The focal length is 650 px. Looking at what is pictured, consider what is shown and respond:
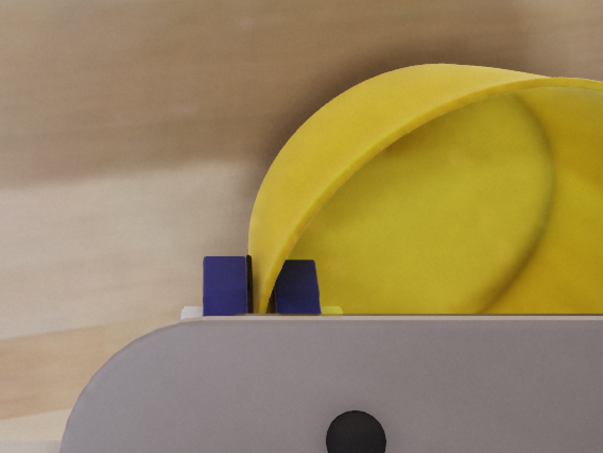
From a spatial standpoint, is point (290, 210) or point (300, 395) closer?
point (300, 395)

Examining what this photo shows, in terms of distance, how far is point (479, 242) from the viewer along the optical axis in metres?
0.214

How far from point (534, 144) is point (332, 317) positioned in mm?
151

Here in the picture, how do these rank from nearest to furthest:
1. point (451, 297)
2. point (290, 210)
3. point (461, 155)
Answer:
1. point (290, 210)
2. point (461, 155)
3. point (451, 297)

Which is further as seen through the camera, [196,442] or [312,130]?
[312,130]

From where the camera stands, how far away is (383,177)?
0.626 feet

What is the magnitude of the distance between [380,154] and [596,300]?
79 mm

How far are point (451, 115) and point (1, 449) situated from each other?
143mm

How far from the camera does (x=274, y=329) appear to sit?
0.066 m

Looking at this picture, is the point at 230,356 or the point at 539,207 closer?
the point at 230,356

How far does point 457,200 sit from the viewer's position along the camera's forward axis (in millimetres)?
203

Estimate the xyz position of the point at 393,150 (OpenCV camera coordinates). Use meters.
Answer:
(0.026, -0.022, 0.187)

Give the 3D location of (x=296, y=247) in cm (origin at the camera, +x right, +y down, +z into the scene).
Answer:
(-0.2, 0.6, 19.4)

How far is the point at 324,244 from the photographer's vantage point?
19.6cm

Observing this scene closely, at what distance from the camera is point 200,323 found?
6.5 centimetres

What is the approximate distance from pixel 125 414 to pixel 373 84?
0.121 m

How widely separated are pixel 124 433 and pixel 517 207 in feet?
0.565

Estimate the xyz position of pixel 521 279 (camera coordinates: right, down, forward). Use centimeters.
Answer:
(7.2, 1.7, 22.3)

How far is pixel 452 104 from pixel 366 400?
0.262 feet

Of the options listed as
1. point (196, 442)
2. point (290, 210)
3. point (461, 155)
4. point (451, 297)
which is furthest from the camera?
point (451, 297)

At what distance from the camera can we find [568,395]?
6.8 cm

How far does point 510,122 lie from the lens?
195 mm

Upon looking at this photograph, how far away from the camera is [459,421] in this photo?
2.64 inches
